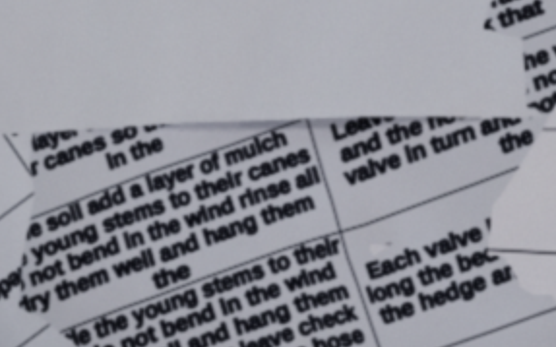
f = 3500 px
The distance between the camera and point (421, 258) comes out to 42.6cm.
Point (524, 157) and point (398, 150) are 1.6cm apart.
The distance between the camera and point (398, 150) comes out to 43.0cm.
Point (243, 117) and point (68, 132) are 2.3cm apart.
The distance from the camera to point (68, 132) is 43.9cm.
The distance between the camera and point (318, 33) comes out to 43.4cm.
Measured from the camera, point (243, 117) is 43.3cm away.
